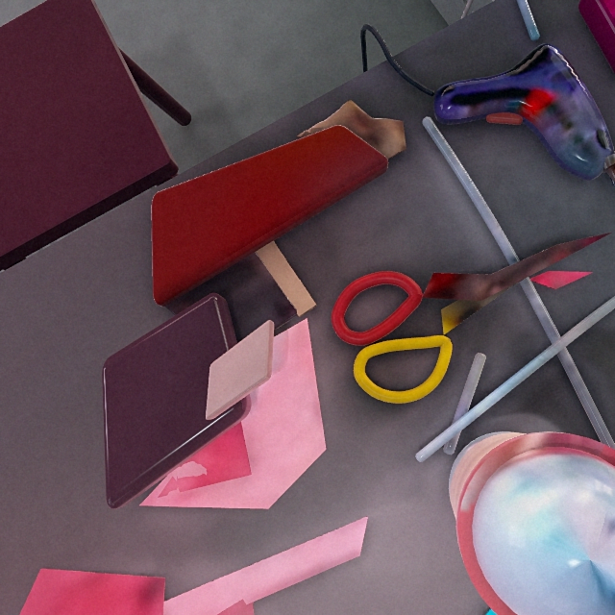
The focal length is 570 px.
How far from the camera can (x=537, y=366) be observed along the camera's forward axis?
0.42 metres

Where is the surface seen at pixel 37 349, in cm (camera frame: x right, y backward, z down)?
(-23.0, -48.7, 3.6)

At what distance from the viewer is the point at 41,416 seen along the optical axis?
476 mm

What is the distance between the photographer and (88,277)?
1.615 ft

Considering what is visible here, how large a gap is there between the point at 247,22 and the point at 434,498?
1239 millimetres

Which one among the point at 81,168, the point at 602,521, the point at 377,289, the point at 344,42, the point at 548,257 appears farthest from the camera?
the point at 344,42

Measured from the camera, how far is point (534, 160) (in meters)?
0.46

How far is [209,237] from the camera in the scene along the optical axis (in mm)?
458

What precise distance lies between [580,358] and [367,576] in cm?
22.7

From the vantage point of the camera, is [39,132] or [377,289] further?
[39,132]

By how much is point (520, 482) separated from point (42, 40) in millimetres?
915

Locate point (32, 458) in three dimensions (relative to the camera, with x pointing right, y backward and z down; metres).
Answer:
(-0.227, -0.471, 0.125)

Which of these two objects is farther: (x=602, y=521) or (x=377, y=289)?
(x=377, y=289)

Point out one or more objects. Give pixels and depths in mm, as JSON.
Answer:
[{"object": "pink paper scrap", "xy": [270, 579], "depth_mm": 429}, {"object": "red pouch", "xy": [226, 220], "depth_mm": 458}, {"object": "dark purple block", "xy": [176, 393], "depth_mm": 428}, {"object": "glue stick", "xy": [597, 315], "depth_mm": 422}, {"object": "purple glue gun", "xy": [571, 110], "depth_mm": 435}]

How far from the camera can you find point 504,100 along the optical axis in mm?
447

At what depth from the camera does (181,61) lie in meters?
1.34

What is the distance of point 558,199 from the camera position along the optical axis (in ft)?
1.48

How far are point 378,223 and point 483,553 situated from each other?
0.28 metres
